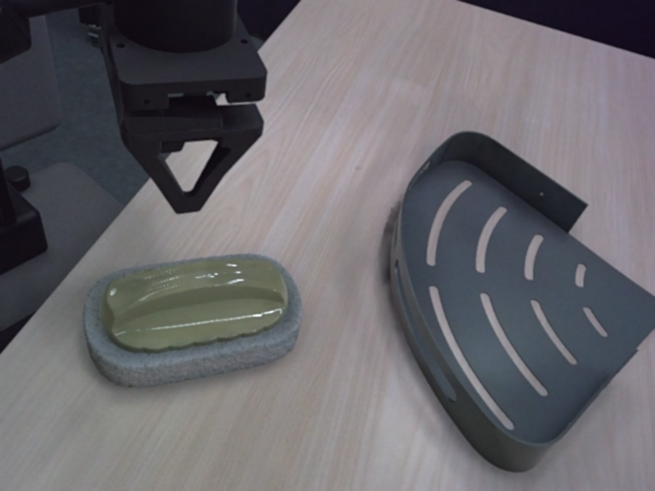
Q: what's the real distance pixel x=329, y=54 to the olive green sponge at pixel x=234, y=316
Round it.
A: Roughly 39 cm.
Q: Pixel x=304, y=239 vs pixel x=158, y=355: how much deeper into the scene is the first? Round it.
A: Close to 12 cm.
Q: Is pixel x=134, y=386 less than 80 cm out from the lens? True or false?
A: true
